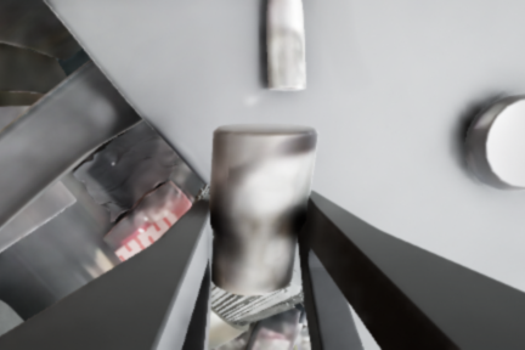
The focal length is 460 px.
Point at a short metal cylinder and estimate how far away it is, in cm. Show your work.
Position in the image: (254, 259)
Endpoints: (256, 295), (266, 124)
Apparent size = sqrt((266 - 256)^2 + (295 - 124)^2) = 171 px
Actual size ≈ 3.7 cm
Distance = focal length * actual size / apparent size = 460 * 3.7 / 171 = 10.0 cm
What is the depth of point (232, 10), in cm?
18.5
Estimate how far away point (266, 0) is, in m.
0.18
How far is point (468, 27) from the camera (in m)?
0.19
